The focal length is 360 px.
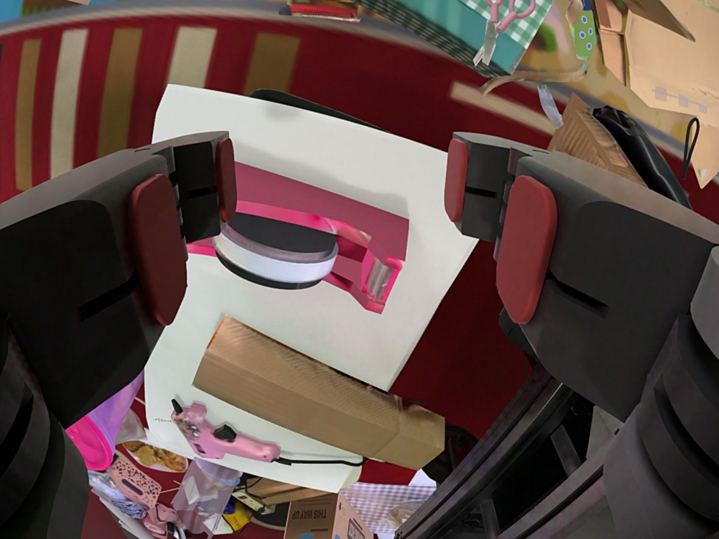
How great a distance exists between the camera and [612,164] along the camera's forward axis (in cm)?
46.2

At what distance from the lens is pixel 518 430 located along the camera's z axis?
1.128ft

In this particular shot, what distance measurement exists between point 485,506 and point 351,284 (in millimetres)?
457

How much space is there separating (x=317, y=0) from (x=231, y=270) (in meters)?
0.399

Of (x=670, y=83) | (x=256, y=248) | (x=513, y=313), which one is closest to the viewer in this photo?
(x=513, y=313)

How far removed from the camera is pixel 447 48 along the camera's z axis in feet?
1.297

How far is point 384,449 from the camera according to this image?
0.369 meters

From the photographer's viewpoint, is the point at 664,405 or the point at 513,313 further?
the point at 513,313

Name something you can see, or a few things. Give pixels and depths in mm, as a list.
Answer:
- pink scissors (505, 23): 299 mm
- pink tape dispenser (287, 254): 207 mm
- pink glue gun (204, 435): 410 mm
- long brown cardboard container (247, 379): 323 mm

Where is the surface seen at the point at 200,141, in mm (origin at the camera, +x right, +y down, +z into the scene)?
(-59, -48, 120)

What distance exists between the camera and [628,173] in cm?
43.0

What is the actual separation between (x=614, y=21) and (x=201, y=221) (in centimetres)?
63.6

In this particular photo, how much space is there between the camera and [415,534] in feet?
1.511

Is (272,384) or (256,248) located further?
(272,384)

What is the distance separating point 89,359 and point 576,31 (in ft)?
2.012

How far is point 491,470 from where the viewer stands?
0.367 meters

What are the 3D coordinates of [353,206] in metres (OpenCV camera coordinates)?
(-0.005, -0.050, 0.283)

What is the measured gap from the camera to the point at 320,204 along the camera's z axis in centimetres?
26.5
